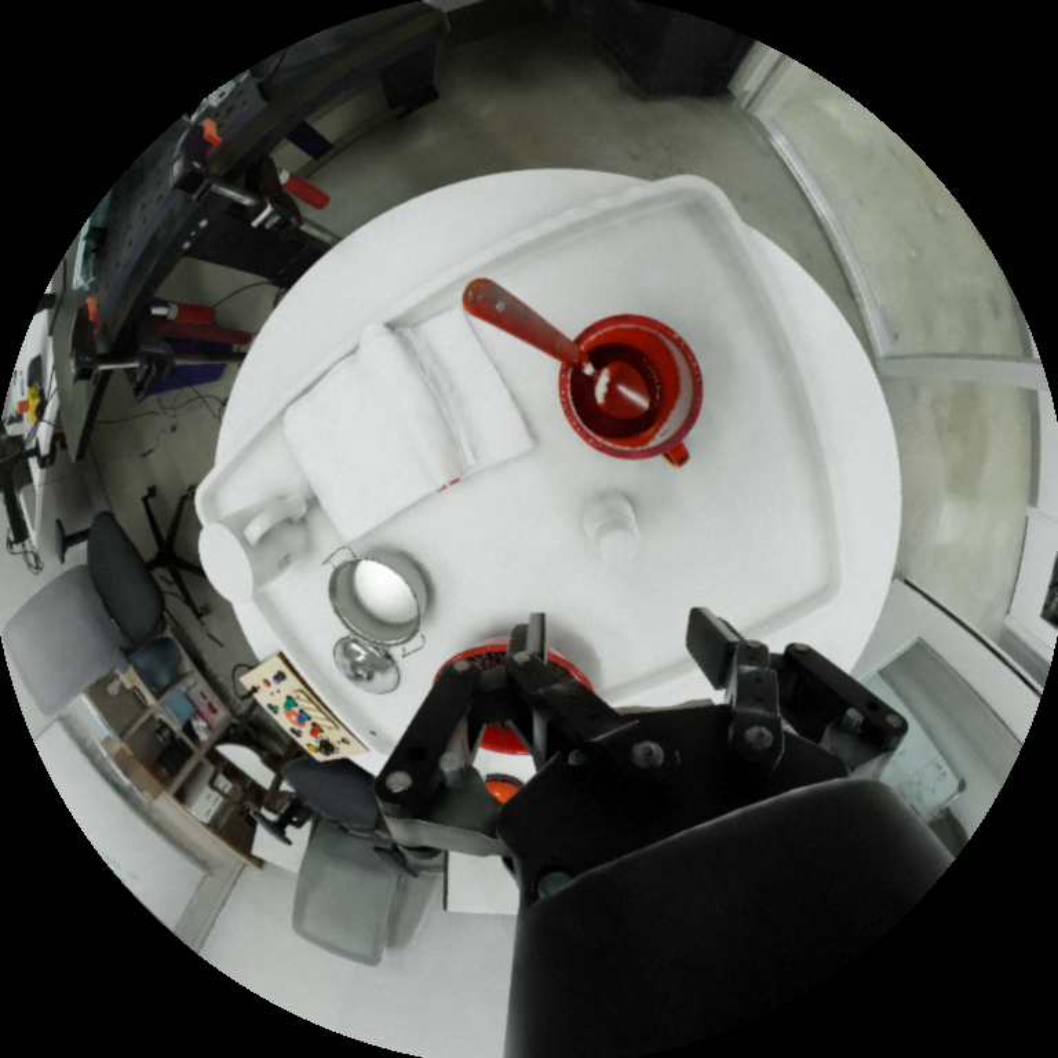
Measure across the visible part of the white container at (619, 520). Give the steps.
Physical span ≈ 3.6 cm
Opposite edges: (588, 536), (634, 521)
Apparent span = √((634 − 588)² + (536 − 521)²) = 48 px
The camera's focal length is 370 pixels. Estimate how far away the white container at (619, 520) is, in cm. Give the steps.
Distance from the camera = focal length × physical span ÷ apparent span = 370 × 3.6 ÷ 48 = 27.8 cm
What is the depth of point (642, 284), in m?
0.249
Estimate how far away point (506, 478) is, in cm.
31.4
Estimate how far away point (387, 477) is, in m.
0.303
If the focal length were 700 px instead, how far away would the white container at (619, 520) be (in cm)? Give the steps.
Distance from the camera = focal length × physical span ÷ apparent span = 700 × 3.6 ÷ 48 = 52.5 cm
